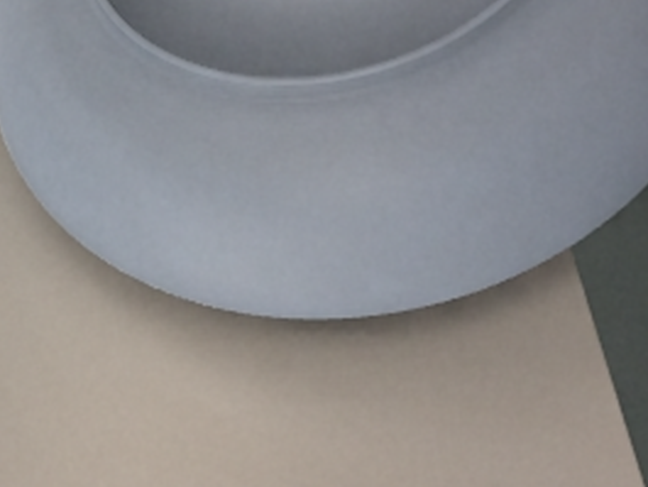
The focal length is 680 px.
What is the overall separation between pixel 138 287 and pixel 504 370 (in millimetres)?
89

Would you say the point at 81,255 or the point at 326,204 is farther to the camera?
the point at 81,255

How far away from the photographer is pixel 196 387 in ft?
0.506

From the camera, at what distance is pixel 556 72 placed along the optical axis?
0.134 m

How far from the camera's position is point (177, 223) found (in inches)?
5.55

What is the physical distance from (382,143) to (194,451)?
0.078 m

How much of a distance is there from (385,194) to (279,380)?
0.052 metres

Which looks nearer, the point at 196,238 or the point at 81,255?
the point at 196,238

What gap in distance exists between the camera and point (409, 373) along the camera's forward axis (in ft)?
0.515

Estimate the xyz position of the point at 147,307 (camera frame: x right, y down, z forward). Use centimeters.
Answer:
(-4.3, 1.5, 16.1)

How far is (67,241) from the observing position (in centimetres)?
16.7

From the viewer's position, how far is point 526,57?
135 mm

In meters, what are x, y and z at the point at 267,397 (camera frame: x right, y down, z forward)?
(-0.013, 0.035, 0.154)

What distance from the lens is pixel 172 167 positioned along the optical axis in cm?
13.9

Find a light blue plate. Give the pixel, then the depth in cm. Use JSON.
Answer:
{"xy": [275, 25], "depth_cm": 14.5}

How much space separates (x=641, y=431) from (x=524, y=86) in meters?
0.882

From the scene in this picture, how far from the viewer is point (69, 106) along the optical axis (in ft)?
0.488
